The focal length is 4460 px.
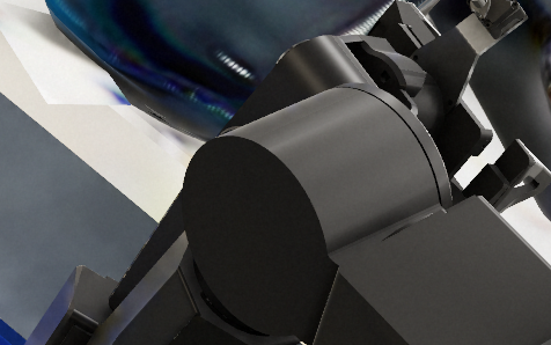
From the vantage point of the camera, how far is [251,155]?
2.500 m

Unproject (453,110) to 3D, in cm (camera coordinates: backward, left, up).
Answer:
(-276.0, -11.0, 3.8)

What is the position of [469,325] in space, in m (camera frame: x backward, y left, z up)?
(-2.437, -0.106, -0.084)

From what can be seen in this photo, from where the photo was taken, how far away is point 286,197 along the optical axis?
248.9cm

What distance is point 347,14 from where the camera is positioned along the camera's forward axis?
323.7 cm

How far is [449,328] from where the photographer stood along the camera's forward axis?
7.981 ft

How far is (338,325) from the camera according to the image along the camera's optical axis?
8.082 feet

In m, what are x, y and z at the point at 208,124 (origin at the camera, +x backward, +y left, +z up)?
(-3.178, 0.047, 0.034)

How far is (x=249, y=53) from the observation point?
3195mm

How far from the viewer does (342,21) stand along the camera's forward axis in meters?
3.233

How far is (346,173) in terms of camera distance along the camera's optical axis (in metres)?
2.496

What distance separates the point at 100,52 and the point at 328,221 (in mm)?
729

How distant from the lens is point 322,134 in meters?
2.508

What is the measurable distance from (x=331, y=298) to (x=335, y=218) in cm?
5.0

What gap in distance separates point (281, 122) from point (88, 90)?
2.301 feet
